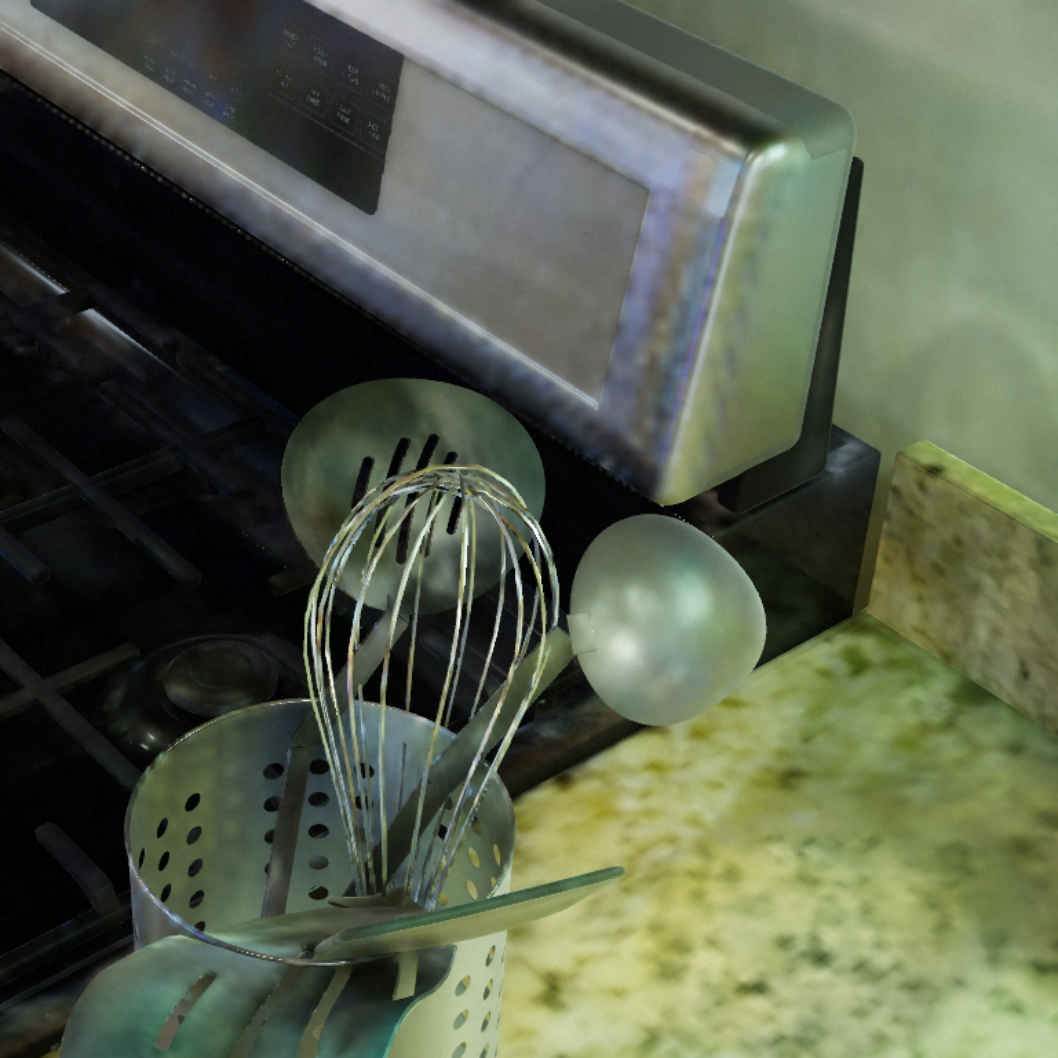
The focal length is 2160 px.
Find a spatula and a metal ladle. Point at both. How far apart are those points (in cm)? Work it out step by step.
Spatula: pixel (518, 901), depth ≈ 54.3 cm
Metal ladle: pixel (652, 576), depth ≈ 70.2 cm
Difference across the image ≈ 8.9 cm
Depth difference = 70.2 − 54.3 = 15.9 cm
Straight-line distance = √(difference across the image² + depth difference²) = √(8.9² + 15.9²) = 18.2 cm
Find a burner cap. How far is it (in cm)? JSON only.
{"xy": [188, 683], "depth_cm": 101.3}
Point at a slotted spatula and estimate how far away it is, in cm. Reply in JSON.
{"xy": [121, 1003], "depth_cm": 57.7}
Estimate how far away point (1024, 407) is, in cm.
99.3
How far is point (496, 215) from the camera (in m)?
0.98
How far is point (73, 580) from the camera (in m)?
1.11
